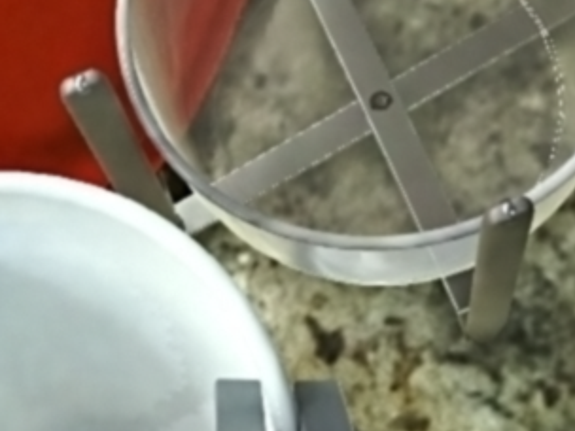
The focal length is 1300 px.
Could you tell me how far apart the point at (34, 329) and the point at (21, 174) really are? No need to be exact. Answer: About 6 centimetres, straight-line.
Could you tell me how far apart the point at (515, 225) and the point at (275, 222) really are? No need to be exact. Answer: About 5 centimetres, straight-line.
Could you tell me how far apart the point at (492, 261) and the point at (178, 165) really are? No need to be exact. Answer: About 7 centimetres, straight-line.
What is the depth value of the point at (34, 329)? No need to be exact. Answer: Around 25 centimetres.
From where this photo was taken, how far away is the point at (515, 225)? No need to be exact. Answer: 25 centimetres, roughly.
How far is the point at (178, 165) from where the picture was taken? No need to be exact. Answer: 28 centimetres from the camera.
